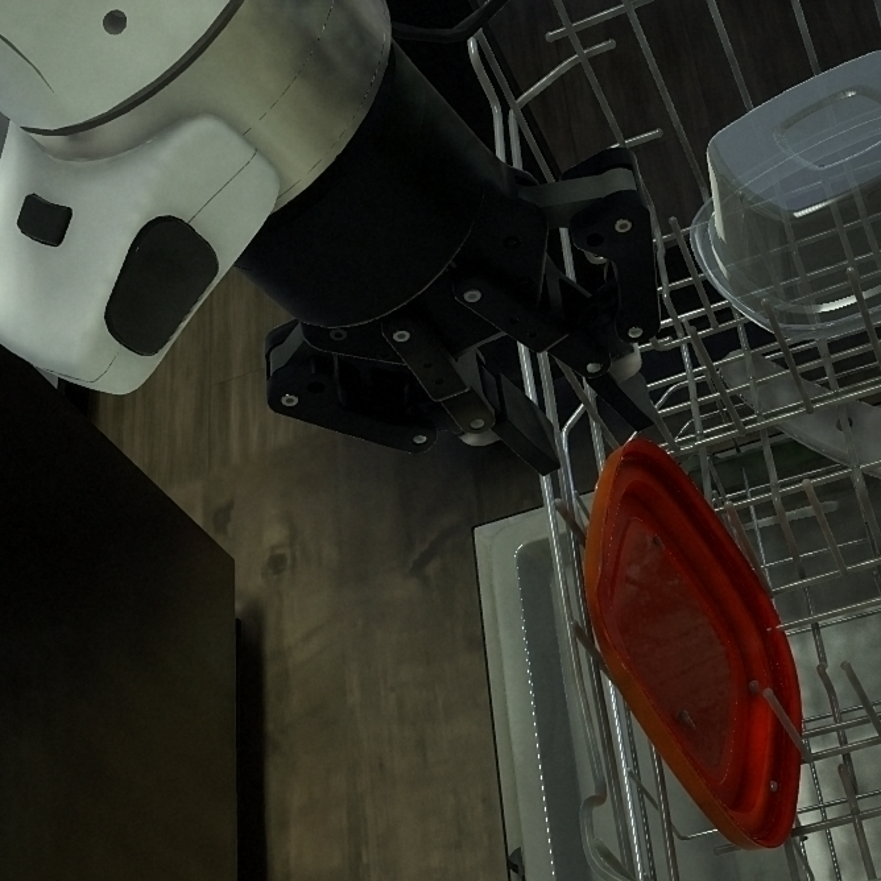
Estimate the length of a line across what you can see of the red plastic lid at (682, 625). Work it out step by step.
Physical size ≈ 17.4 cm
Edges: (598, 482), (795, 816)
Apparent size = √((795 - 598)² + (816 - 482)²) = 388 px
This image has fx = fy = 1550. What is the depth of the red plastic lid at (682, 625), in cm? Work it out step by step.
Distance = focal length × physical size / apparent size = 1550 × 17.4 / 388 = 69.5 cm
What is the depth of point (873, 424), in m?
0.82
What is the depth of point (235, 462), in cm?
167.2
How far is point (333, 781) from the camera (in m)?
1.42
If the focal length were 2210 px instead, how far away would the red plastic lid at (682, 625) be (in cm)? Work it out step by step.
Distance = focal length × physical size / apparent size = 2210 × 17.4 / 388 = 99.1 cm
